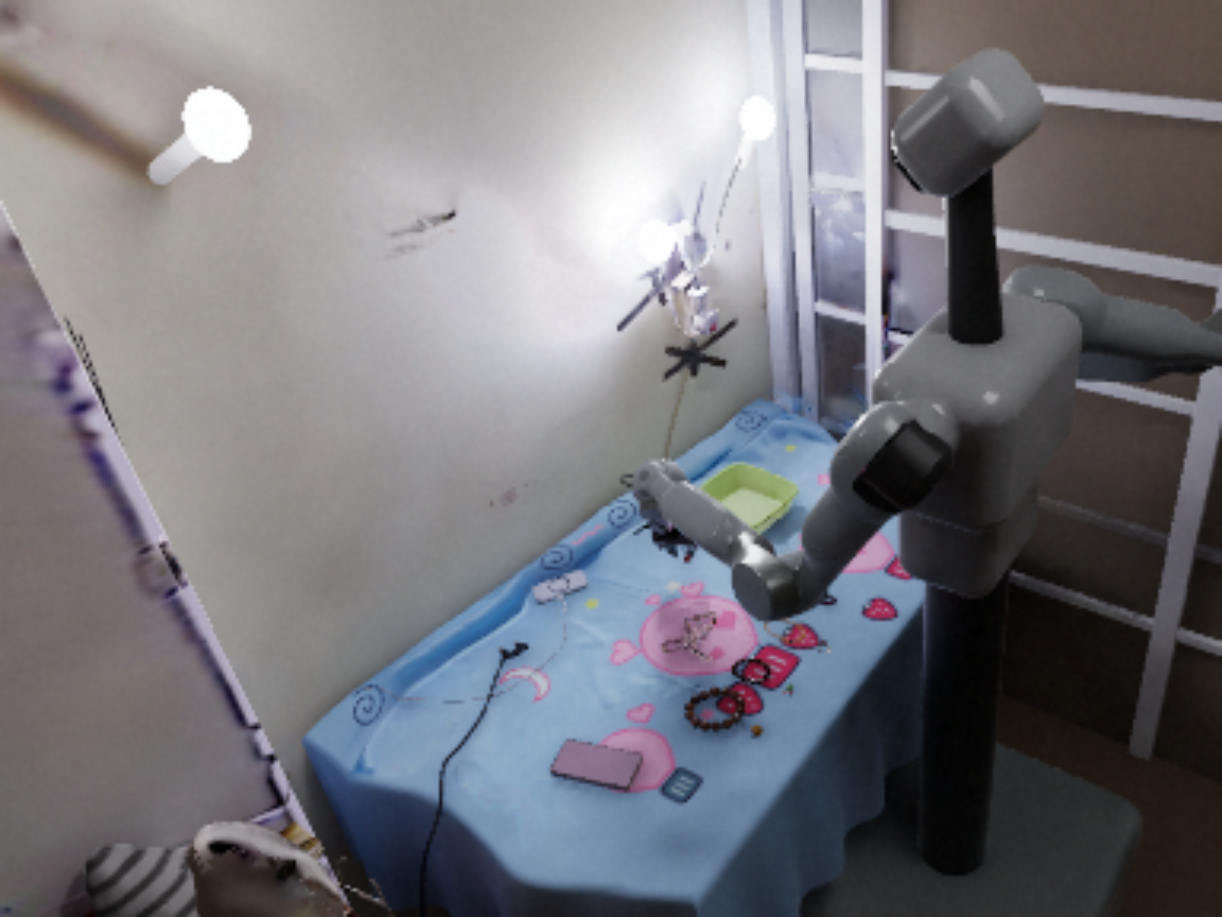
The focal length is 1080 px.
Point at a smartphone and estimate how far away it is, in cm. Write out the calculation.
Location: (618, 765)
Opposite edges: (557, 757), (638, 773)
Span in the image = sqrt((638 - 557)^2 + (773 - 757)^2) = 83 px
Real span: about 14.1 cm
Depth = focal length * real span / span in the image = 1080 * 14.1 / 83 = 183.5 cm
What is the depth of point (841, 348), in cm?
249.5
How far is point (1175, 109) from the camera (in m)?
1.740
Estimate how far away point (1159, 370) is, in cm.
169.8
